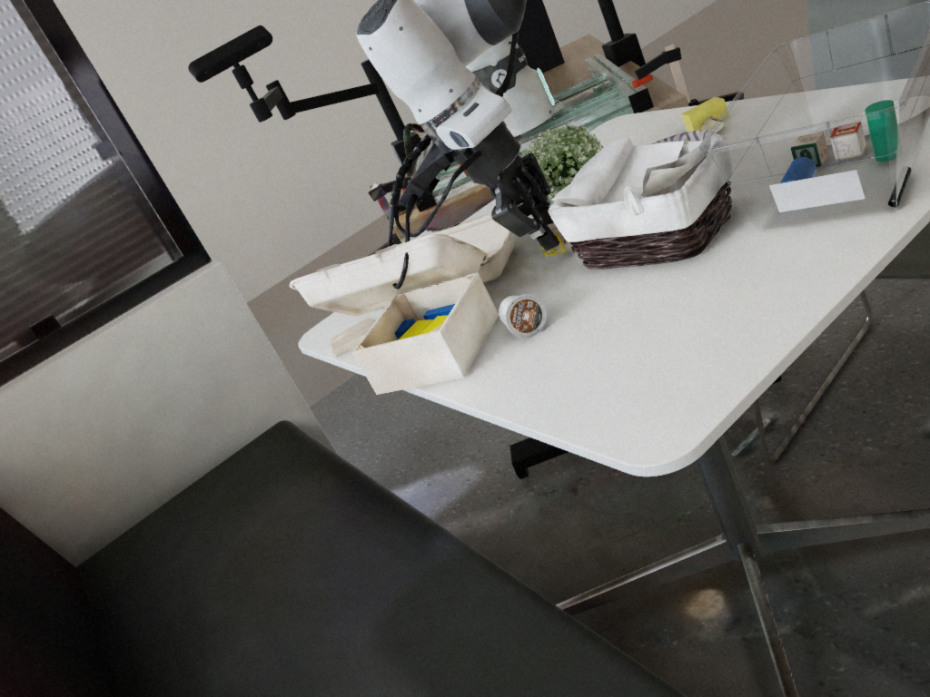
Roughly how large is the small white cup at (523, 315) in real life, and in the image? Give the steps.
Real span ~ 5.5 cm
Edges: (499, 315), (546, 315)
Span in the image = 546 - 499 = 47 px
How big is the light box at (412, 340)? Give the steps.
Real span ~ 18.2 cm
Edges: (354, 356), (497, 317)
Span in the image = sqrt((497 - 354)**2 + (356 - 317)**2) = 148 px
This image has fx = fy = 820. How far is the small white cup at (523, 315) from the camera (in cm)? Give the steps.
Depth = focal length * real span / span in the image = 820 * 5.5 / 47 = 96.0 cm
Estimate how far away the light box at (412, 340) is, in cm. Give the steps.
Depth = focal length * real span / span in the image = 820 * 18.2 / 148 = 100.8 cm
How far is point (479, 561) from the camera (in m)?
1.044
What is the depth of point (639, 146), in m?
1.025
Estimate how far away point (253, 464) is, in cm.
154.2
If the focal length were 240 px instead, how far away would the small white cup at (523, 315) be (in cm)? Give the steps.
Depth = focal length * real span / span in the image = 240 * 5.5 / 47 = 28.1 cm
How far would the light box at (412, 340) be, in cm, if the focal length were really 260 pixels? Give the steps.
Depth = focal length * real span / span in the image = 260 * 18.2 / 148 = 32.0 cm
